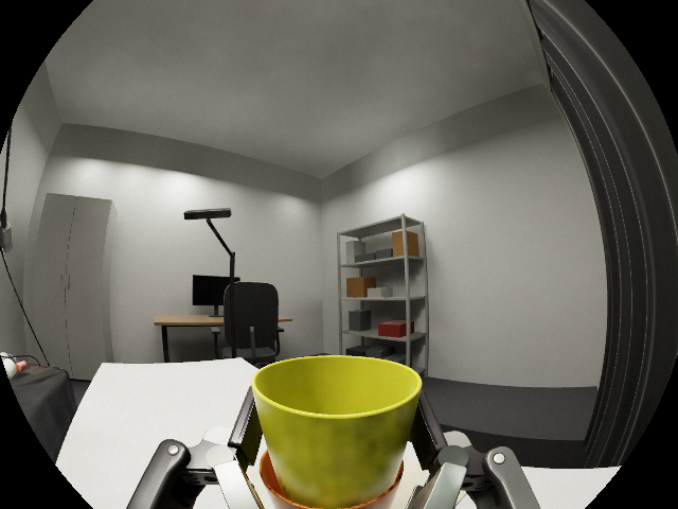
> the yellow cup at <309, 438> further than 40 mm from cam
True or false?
True.
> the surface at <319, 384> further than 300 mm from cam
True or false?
False.
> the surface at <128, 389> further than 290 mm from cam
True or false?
True.
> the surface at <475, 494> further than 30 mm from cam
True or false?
True.
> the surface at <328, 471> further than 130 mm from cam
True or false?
False.
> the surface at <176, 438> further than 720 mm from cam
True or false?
False.
